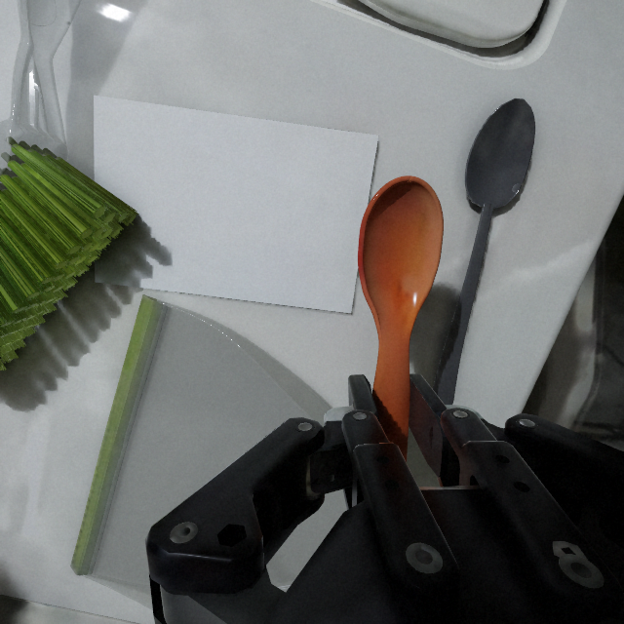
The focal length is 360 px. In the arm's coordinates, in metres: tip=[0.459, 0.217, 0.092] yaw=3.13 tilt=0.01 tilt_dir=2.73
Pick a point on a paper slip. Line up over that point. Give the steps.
Paper slip: at (285, 196)
Where the gripper would land: (364, 349)
Error right in the picture ≈ -0.046 m
Error up in the picture ≈ 0.090 m
Picture right, in the arm's axes = (cos(yaw), sin(yaw)) = (cos(3.13), sin(3.13)) = (-1.000, 0.012)
Picture up, in the arm's axes = (-sin(yaw), cos(yaw)) = (-0.012, -1.000)
Move = error right * picture right + error up * picture up = -0.046 * (-1.000, 0.012) + 0.090 * (-0.012, -1.000) = (0.045, -0.091) m
New position = tip + move = (0.459, 0.217) + (0.045, -0.091) = (0.504, 0.126) m
Distance to move = sqrt(0.045^2 + (-0.091)^2) = 0.102 m
Lined up already (within 0.02 m)? 0.102 >= 0.02, so no
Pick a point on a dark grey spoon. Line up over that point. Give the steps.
Dark grey spoon: at (515, 130)
Where the gripper would land: (364, 349)
Error right in the picture ≈ 0.075 m
Error up in the picture ≈ 0.121 m
Picture right, in the arm's axes = (cos(yaw), sin(yaw)) = (cos(3.13), sin(3.13)) = (-1.000, 0.012)
Picture up, in the arm's axes = (-sin(yaw), cos(yaw)) = (-0.012, -1.000)
Move = error right * picture right + error up * picture up = 0.075 * (-1.000, 0.012) + 0.121 * (-0.012, -1.000) = (-0.076, -0.120) m
New position = tip + move = (0.459, 0.217) + (-0.076, -0.120) = (0.383, 0.097) m
Distance to move = sqrt((-0.076)^2 + (-0.120)^2) = 0.142 m
Lined up already (within 0.02 m)? 0.142 >= 0.02, so no
